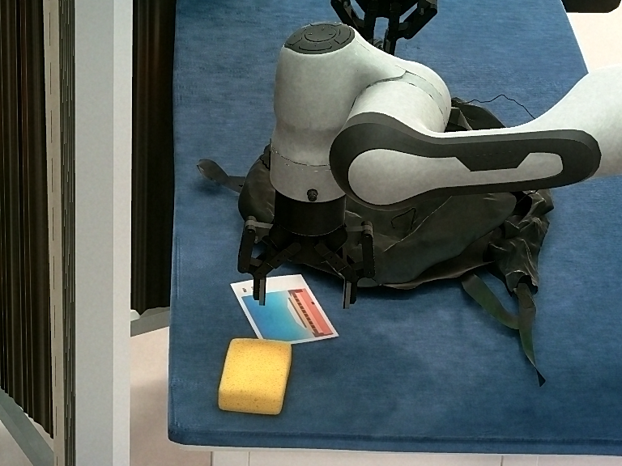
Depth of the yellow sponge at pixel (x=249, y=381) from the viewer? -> 2.3 m.
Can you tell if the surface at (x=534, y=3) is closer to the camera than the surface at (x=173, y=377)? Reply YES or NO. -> NO.
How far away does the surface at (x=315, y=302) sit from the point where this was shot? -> 2.5 m.
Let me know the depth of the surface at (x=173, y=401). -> 2.3 m.
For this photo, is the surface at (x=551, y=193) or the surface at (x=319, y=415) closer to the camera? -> The surface at (x=319, y=415).
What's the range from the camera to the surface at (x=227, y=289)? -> 2.5 m.
